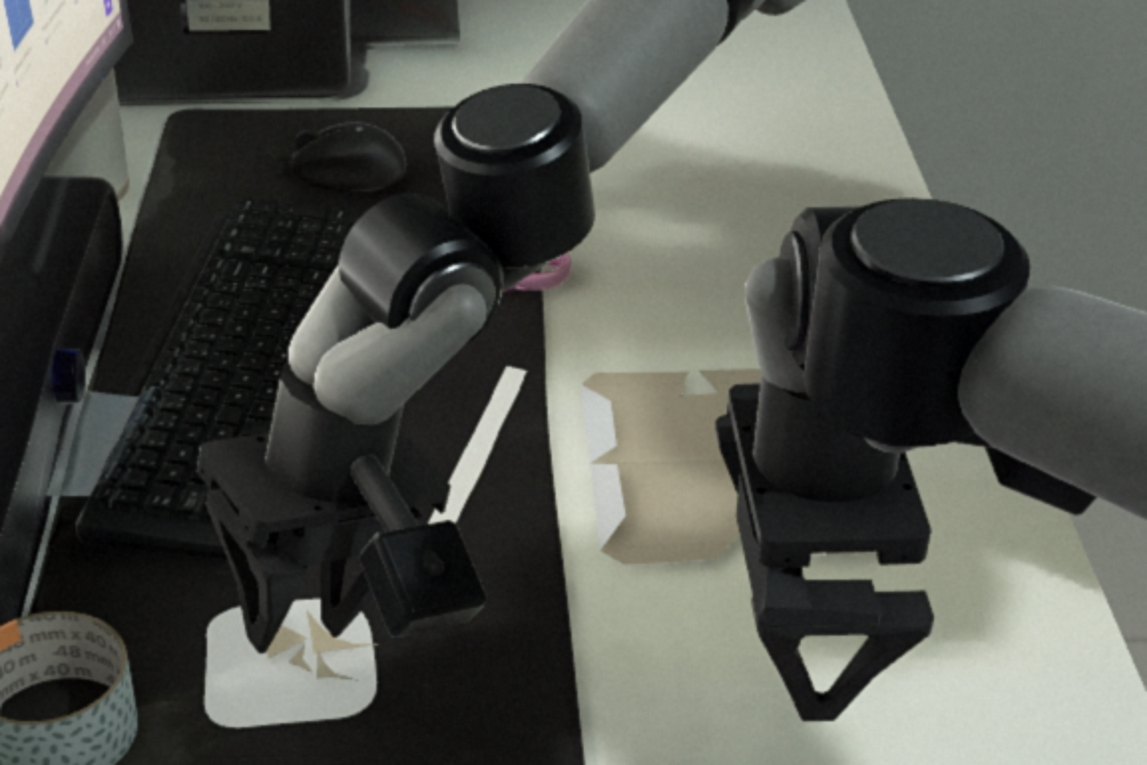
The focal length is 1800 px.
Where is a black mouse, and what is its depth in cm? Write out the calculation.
Position in the image: (369, 170)
Opposite edges: (293, 156), (404, 156)
Apparent size = 404 - 293 = 111 px
True size: about 8.1 cm
Depth = focal length * true size / apparent size = 1800 * 8.1 / 111 = 131.4 cm
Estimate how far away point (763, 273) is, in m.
0.621
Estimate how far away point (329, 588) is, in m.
0.884
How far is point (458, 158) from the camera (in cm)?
75.6
